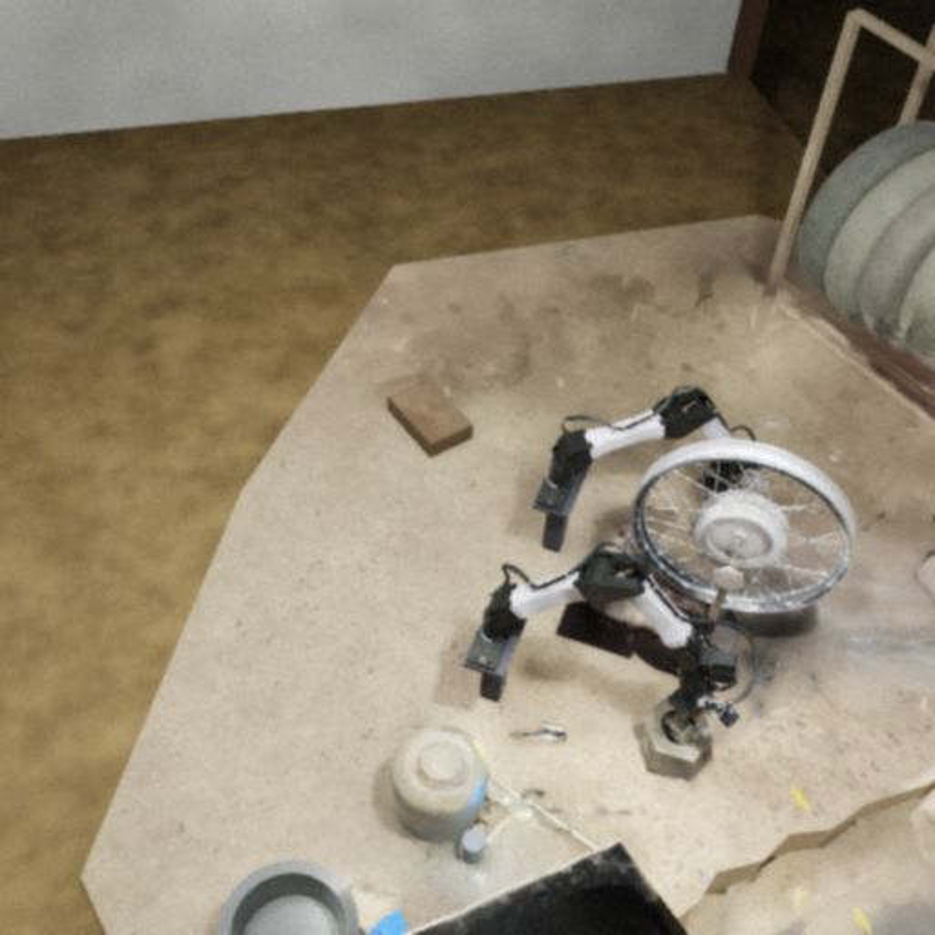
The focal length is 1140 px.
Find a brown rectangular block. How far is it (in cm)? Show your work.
Pixel: (409, 406)
Edge pixels: (410, 434), (449, 400)
Size in the image = √((449 − 410)² + (434 − 400)²) = 52 px
True size ≈ 15.9 cm
Distance from the camera = focal length × true size ÷ size in the image = 1140 × 15.9 ÷ 52 = 348.6 cm
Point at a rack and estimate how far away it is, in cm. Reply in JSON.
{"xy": [882, 28], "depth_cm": 285.7}
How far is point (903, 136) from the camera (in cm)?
311.1
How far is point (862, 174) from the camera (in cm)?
310.5
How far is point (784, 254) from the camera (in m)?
3.47
